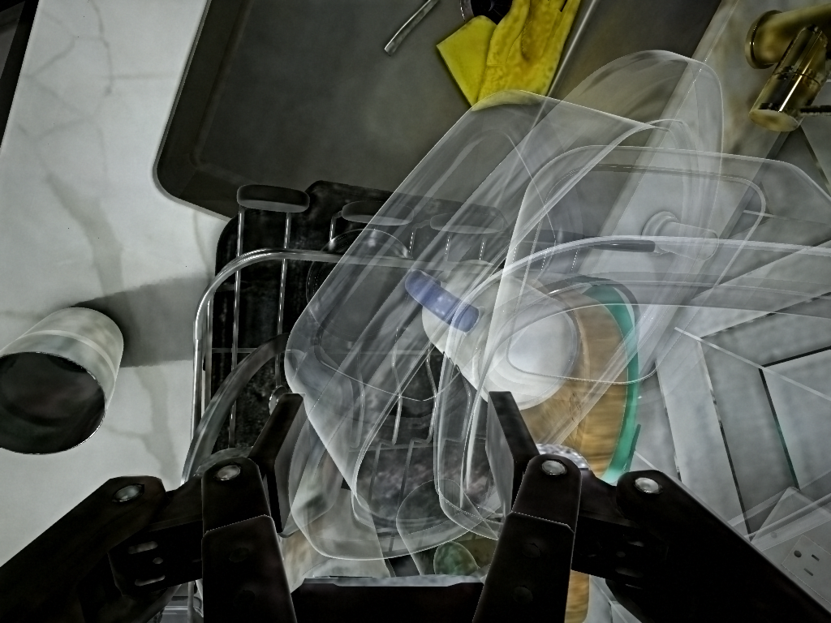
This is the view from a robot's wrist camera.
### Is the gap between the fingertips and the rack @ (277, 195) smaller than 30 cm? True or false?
True.

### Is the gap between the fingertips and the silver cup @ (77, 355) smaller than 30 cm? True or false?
True.

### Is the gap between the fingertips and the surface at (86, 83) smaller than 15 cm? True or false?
False.

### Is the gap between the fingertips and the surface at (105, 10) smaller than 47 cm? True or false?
True.

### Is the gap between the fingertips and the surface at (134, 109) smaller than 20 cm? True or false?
False.

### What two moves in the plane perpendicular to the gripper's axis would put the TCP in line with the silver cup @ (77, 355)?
Left by 19.5 cm, down by 3.1 cm.

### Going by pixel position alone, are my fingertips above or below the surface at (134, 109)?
Below.

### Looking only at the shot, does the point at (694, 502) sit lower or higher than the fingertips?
Lower.

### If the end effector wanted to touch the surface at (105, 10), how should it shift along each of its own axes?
Left by 19.0 cm, up by 17.1 cm, forward by 20.6 cm.

